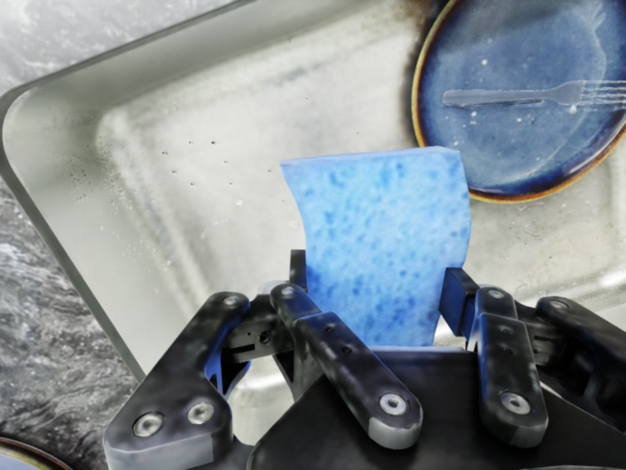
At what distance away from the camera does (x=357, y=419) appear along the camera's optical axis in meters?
0.07

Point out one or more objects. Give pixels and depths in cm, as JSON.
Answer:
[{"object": "fork", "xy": [568, 91], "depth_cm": 33.9}]

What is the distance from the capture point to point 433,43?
316 millimetres

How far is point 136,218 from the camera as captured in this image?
1.222 ft

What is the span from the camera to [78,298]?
0.874 feet

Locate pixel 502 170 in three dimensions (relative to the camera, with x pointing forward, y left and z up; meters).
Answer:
(0.369, -0.200, 0.068)

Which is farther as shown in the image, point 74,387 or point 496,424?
point 74,387

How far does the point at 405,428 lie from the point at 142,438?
0.05m

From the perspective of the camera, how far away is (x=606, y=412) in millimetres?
100

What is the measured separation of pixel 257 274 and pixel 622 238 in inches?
17.07

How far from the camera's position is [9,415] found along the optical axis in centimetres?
30.5

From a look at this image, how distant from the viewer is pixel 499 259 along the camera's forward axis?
42.6 cm

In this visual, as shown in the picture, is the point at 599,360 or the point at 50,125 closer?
the point at 599,360

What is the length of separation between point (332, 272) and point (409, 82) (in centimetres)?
27.8

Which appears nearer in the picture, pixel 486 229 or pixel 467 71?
pixel 467 71

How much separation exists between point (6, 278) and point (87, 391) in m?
0.11

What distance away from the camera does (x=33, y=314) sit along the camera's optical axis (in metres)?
0.27

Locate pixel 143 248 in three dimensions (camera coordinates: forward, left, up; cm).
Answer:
(37.3, 18.2, -1.4)
